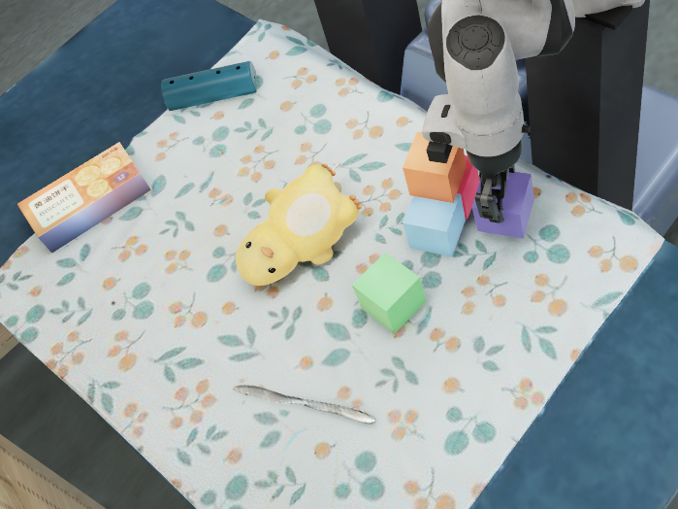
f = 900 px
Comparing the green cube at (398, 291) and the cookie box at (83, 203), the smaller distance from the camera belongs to the green cube.
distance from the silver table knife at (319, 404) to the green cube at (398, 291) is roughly 0.6 ft
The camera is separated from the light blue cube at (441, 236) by 4.4 ft.
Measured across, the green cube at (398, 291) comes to 0.3 ft.
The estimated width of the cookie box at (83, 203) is 0.3 ft.
